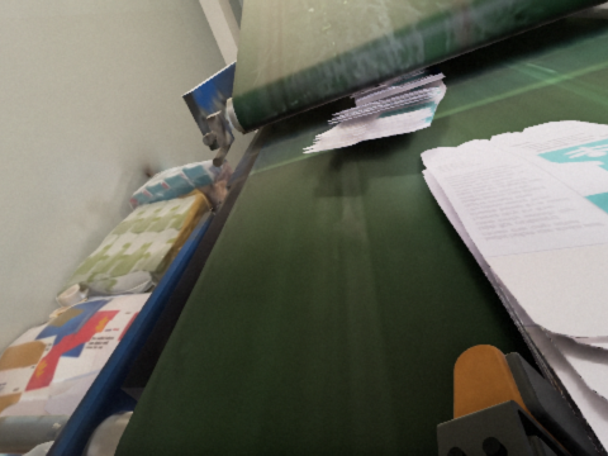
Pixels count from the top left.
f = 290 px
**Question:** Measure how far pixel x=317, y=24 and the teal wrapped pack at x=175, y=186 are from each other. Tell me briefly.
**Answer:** I get 35.0 inches.

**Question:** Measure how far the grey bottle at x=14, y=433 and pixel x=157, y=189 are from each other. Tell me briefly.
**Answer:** I get 32.9 inches.

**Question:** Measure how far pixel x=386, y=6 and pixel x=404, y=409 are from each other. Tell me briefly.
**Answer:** I get 15.4 inches.

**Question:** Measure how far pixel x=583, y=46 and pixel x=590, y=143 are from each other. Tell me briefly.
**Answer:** I get 9.9 inches.

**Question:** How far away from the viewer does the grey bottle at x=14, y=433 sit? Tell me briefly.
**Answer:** About 18.2 inches.

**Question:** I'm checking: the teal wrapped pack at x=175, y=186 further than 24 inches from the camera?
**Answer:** Yep

